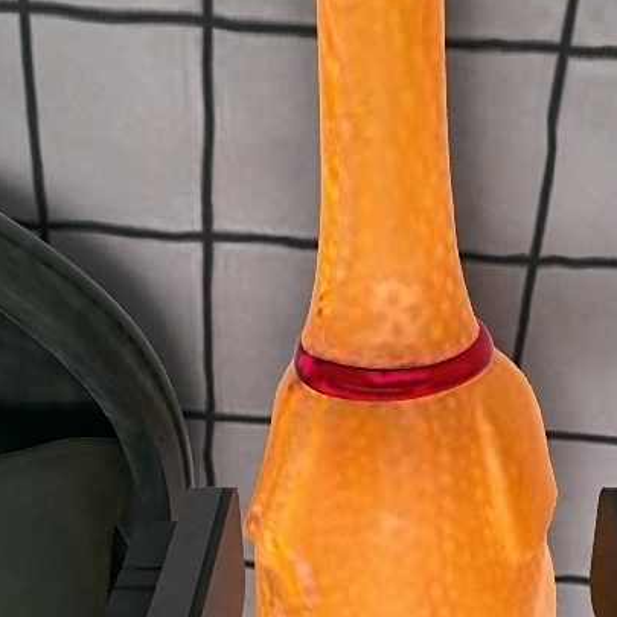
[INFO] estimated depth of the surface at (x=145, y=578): 0.14 m.
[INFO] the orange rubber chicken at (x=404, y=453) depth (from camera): 0.21 m.
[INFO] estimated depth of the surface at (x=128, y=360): 0.23 m.
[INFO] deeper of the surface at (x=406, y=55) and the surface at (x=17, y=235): The surface at (x=17, y=235).
